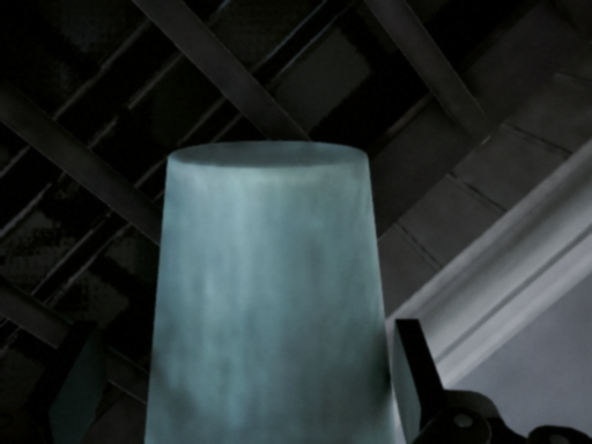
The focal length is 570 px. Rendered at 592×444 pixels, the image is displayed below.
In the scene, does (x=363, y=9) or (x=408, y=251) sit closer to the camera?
(x=363, y=9)

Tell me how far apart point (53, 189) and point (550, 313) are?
0.686 ft

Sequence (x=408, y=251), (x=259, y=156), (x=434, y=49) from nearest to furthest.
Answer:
1. (x=259, y=156)
2. (x=434, y=49)
3. (x=408, y=251)

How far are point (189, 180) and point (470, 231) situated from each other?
206 millimetres

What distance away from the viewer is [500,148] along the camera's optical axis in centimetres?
33.6

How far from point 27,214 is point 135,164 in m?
0.04

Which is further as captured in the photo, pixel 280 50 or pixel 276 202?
pixel 280 50

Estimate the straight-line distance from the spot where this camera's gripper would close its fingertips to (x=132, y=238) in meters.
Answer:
0.07

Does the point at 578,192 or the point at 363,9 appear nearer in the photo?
the point at 363,9

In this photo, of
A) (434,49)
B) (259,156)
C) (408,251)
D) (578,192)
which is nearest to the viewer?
(259,156)

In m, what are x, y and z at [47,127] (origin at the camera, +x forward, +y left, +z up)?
(0.165, 0.072, 0.027)

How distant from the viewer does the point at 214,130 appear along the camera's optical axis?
0.706ft

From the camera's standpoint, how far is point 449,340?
0.860ft

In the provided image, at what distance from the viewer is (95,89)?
22.0 cm

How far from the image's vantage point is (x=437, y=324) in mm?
260

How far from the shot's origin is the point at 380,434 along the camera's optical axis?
158mm

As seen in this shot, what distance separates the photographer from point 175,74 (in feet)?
0.69

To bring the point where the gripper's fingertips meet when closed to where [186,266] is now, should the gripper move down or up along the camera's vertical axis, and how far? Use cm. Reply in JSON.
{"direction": "up", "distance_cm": 2.2}

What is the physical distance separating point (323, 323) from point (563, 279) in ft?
0.49

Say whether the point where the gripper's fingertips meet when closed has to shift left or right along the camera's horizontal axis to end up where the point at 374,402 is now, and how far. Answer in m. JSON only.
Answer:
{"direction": "right", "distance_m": 0.035}

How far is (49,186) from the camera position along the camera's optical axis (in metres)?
0.22

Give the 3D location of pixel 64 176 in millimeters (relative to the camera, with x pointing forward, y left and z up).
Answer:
(216, 88, 17)

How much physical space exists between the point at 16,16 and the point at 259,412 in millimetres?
166

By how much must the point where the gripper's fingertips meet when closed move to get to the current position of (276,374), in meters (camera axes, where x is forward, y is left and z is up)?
(-0.042, -0.009, -0.004)

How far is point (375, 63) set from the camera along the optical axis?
0.712 feet

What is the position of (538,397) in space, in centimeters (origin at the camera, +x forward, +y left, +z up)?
(22.4, -9.5, -6.9)

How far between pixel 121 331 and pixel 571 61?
297 mm
